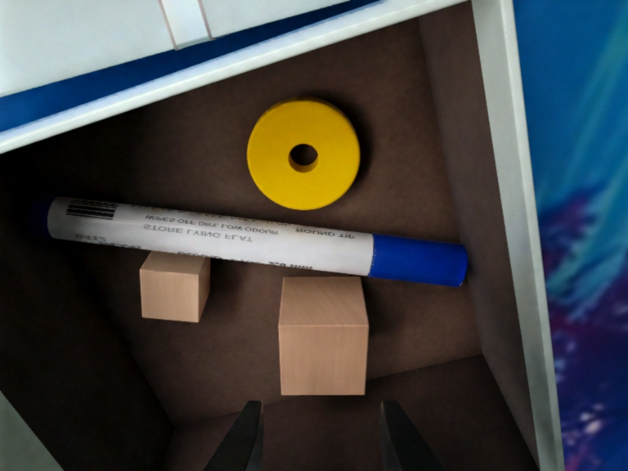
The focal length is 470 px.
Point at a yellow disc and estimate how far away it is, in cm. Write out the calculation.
Position in the image: (274, 153)
Endpoints: (279, 204), (329, 103)
Size in the image = sqrt((329 - 279)^2 + (204 - 103)^2) = 113 px
Actual size ≈ 3.7 cm
Distance = focal length * actual size / size in the image = 470 * 3.7 / 113 = 15.4 cm
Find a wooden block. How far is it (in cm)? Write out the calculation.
Position in the image: (338, 341)
Endpoints: (323, 277), (323, 394)
Size in the image = 394 - 277 = 117 px
Actual size ≈ 4.2 cm
Distance = focal length * actual size / size in the image = 470 * 4.2 / 117 = 16.9 cm
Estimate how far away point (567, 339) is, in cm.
19.5
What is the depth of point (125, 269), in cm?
17.8
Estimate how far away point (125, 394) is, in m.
0.186
